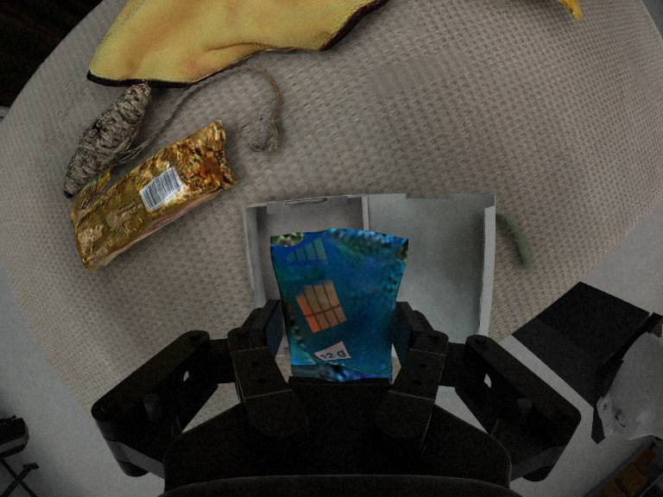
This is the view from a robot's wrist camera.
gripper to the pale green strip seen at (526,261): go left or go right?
right
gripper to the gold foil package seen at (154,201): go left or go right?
left
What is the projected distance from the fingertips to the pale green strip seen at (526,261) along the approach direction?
11.1 centimeters
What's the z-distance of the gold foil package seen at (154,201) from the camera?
20.5 centimeters
